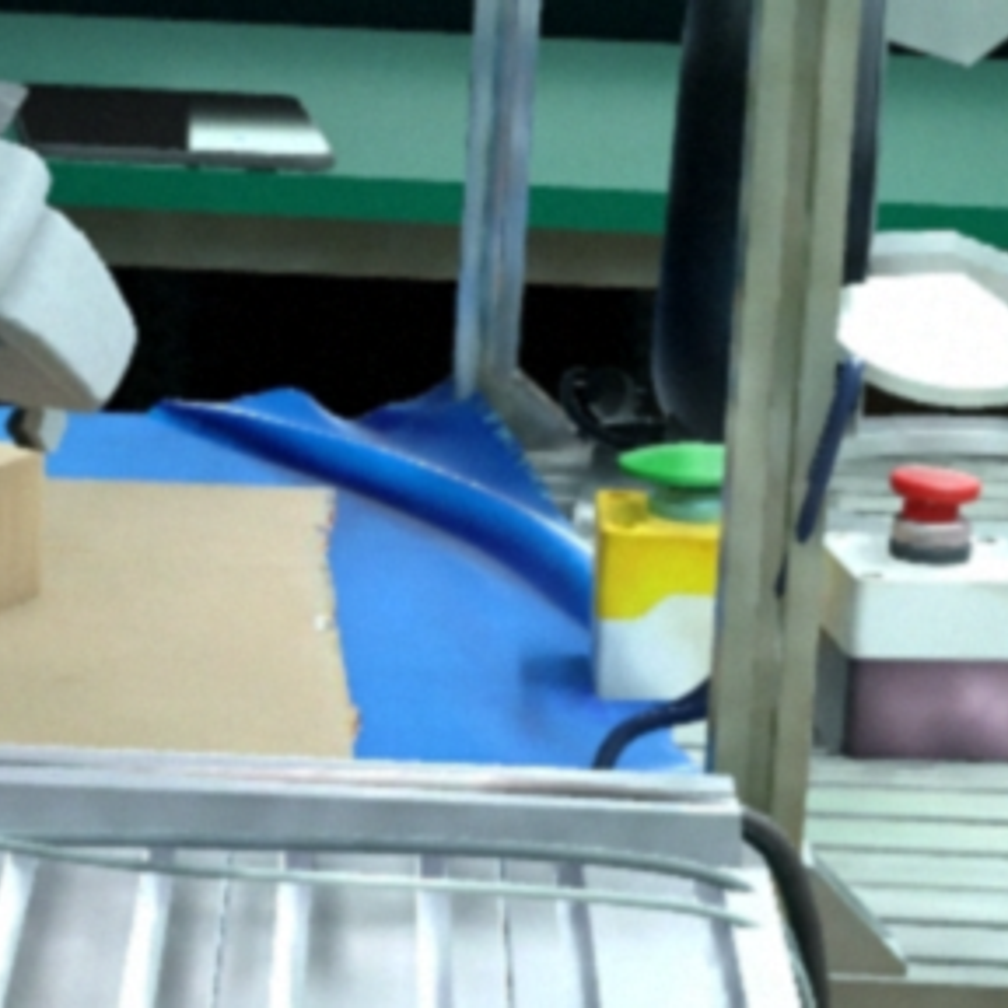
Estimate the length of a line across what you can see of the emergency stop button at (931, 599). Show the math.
True size ≈ 10.6 cm
Endpoints: (921, 759), (941, 469)
Size in pixels = √((941 − 921)² + (759 − 469)²) = 291 px
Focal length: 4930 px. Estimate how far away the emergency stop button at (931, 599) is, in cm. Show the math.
Depth = focal length × true size / size in pixels = 4930 × 10.6 / 291 = 179.6 cm
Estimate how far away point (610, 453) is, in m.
2.233
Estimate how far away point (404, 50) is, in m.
3.519
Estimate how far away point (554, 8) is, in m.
3.621
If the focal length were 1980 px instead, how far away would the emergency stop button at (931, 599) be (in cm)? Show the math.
Depth = focal length × true size / size in pixels = 1980 × 10.6 / 291 = 72.1 cm
